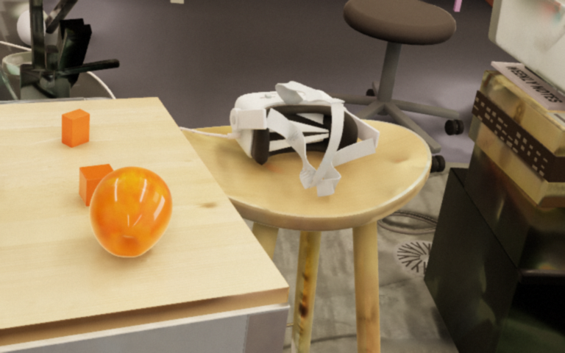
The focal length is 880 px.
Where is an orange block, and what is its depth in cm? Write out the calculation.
Pixel: (73, 128)
Edge pixels: (75, 110), (75, 146)
Span in the image = 146 - 110 = 36 px
Actual span: about 4.2 cm
Depth = focal length * actual span / span in the image = 880 * 4.2 / 36 = 102.7 cm
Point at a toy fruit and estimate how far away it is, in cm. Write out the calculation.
Pixel: (114, 212)
Edge pixels: (98, 241), (161, 178)
Span in the image = sqrt((161 - 98)^2 + (241 - 178)^2) = 89 px
Actual span: about 8.4 cm
Depth = focal length * actual span / span in the image = 880 * 8.4 / 89 = 83.1 cm
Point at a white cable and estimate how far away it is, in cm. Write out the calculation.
Pixel: (229, 135)
Edge pixels: (186, 131), (240, 136)
Span in the image = sqrt((240 - 186)^2 + (136 - 131)^2) = 54 px
Actual span: about 8.4 cm
Depth = focal length * actual span / span in the image = 880 * 8.4 / 54 = 136.9 cm
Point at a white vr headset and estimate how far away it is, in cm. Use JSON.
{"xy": [333, 132], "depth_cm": 115.6}
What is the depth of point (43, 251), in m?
0.825
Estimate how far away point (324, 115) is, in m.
1.324
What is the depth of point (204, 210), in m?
0.928
